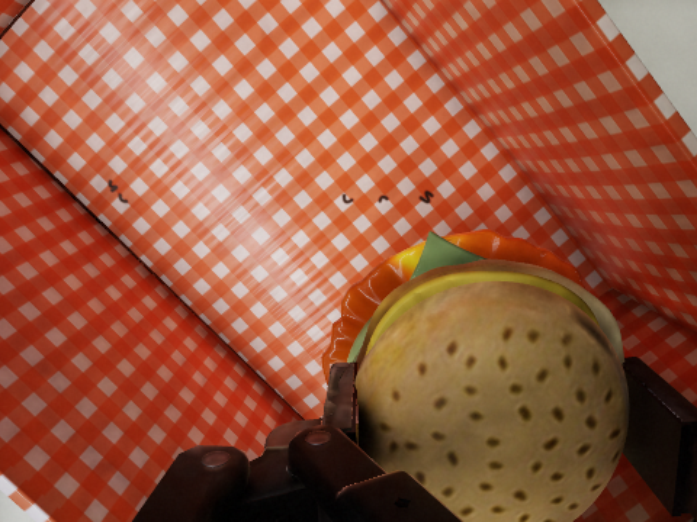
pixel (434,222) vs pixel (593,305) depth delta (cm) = 8
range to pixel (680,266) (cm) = 17
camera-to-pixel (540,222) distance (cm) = 23
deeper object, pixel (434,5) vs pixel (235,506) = pixel (434,5)
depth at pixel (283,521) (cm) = 10
